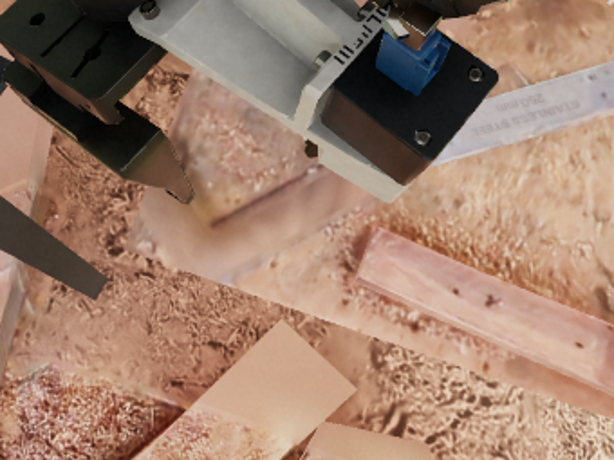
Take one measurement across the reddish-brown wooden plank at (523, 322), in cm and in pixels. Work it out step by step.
Real size: about 4.1 cm
Endpoints: (511, 351), (536, 294)
Apparent size = sqrt((536 - 511)^2 + (351 - 294)^2) = 62 px
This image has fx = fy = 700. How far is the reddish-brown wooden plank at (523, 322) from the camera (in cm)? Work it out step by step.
Depth = focal length * real size / apparent size = 700 * 4.1 / 62 = 46.3 cm
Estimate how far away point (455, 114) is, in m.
0.162
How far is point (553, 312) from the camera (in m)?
0.455
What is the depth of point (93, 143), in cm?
22.4
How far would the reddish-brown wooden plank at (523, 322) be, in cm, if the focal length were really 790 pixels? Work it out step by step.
Depth = focal length * real size / apparent size = 790 * 4.1 / 62 = 52.2 cm
